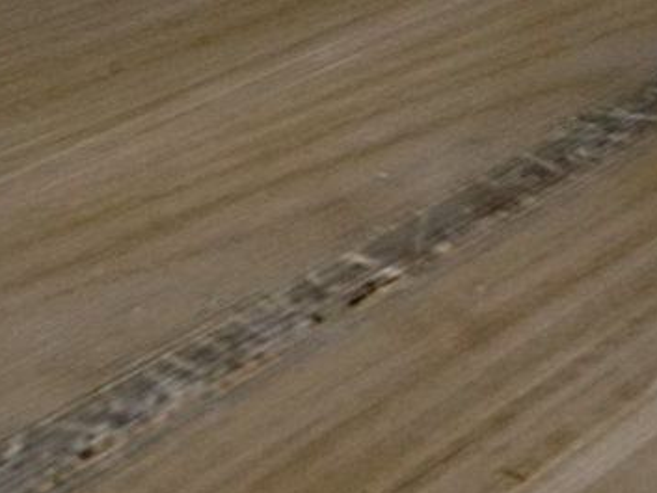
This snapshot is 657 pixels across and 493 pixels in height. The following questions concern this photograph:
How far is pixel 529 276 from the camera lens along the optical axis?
353 mm

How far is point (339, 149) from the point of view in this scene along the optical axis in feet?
1.29

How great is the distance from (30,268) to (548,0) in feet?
0.66

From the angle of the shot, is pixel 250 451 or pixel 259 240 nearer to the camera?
pixel 250 451

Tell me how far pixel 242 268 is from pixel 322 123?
0.07m

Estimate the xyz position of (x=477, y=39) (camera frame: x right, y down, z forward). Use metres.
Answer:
(0.047, -0.065, 0.442)

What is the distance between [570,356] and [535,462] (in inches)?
1.42

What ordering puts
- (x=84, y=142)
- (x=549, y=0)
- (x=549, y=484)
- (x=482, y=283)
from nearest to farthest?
1. (x=549, y=484)
2. (x=482, y=283)
3. (x=84, y=142)
4. (x=549, y=0)

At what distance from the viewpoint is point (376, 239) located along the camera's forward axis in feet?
1.19

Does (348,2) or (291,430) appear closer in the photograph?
(291,430)

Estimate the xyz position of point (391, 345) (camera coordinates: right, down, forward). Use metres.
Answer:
(0.015, 0.024, 0.332)

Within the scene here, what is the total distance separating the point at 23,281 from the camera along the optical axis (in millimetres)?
348

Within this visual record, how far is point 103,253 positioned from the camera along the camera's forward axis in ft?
1.17

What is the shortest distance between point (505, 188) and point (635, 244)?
0.04m

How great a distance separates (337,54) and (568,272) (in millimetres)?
118

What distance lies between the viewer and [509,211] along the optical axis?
0.37 metres

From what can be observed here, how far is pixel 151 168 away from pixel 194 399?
91 millimetres

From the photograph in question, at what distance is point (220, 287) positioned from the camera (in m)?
0.35

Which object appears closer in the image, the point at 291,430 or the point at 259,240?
the point at 291,430

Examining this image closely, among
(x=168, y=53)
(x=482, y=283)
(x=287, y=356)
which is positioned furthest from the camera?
(x=168, y=53)

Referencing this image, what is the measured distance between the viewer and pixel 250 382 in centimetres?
32.2

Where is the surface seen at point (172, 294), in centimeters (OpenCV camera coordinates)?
(-3.9, 1.2, 34.5)

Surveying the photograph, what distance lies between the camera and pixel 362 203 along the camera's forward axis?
37.5cm
